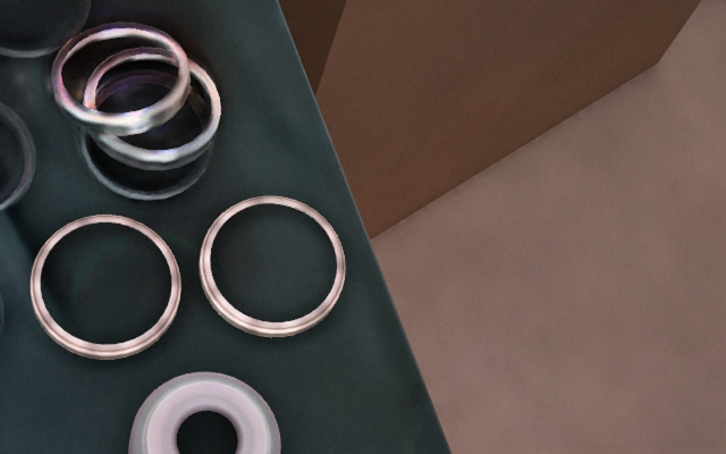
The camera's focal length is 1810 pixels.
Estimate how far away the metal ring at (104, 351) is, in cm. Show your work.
Real span ~ 7.0 cm
Opposite edges: (30, 287), (181, 287)
Apparent span = 181 - 30 = 151 px
Distance = focal length * real span / apparent span = 1810 * 7.0 / 151 = 83.9 cm
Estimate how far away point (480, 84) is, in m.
1.410
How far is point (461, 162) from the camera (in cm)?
160.0
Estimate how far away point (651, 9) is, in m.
1.550
